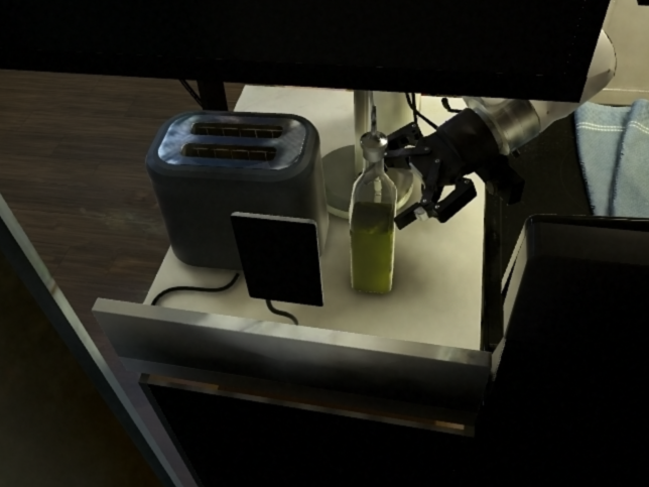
Who is nearer to the camera, the glass oil bottle at (x=375, y=239) or the surface at (x=645, y=7)? Use a full sentence. Checking the glass oil bottle at (x=375, y=239) against the surface at (x=645, y=7), the one with less depth is the glass oil bottle at (x=375, y=239).
What's the camera's distance to the bottle pourer at (x=369, y=143)? Use inches. Use a full sentence. The bottle pourer at (x=369, y=143) is at a depth of 27.4 in.
What depth does the camera see the surface at (x=402, y=235) at? Use inches. Use a full sentence. The picture puts the surface at (x=402, y=235) at a depth of 37.4 in.
Which one is more in the foreground, the surface at (x=54, y=458) or the surface at (x=320, y=72)? Use a full sentence. Comparing the surface at (x=54, y=458) and the surface at (x=320, y=72), the smaller distance from the camera belongs to the surface at (x=320, y=72).
If I'm looking through this camera, how far away is the surface at (x=10, y=452)? Use inches. Use a full sentence. The surface at (x=10, y=452) lies at roughly 28.0 in from the camera.
please estimate depth for the surface at (x=10, y=398)
Use inches. Use a full sentence. The distance between the lens and the surface at (x=10, y=398) is 27.6 in.
Along the viewing direction, how far away is the surface at (x=641, y=453)? Use inches. Use a full sentence. In this image, the depth of the surface at (x=641, y=453) is roughly 30.5 in.
